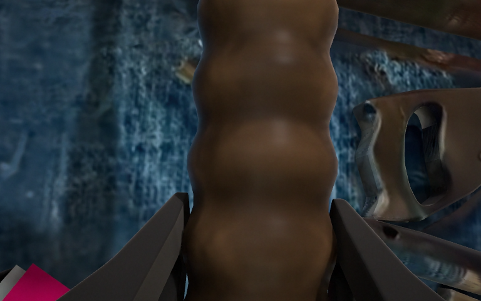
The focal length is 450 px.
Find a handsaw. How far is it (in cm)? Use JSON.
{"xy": [458, 172], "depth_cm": 34.5}
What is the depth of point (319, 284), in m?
0.091
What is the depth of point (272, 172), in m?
0.089
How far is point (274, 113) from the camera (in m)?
0.092
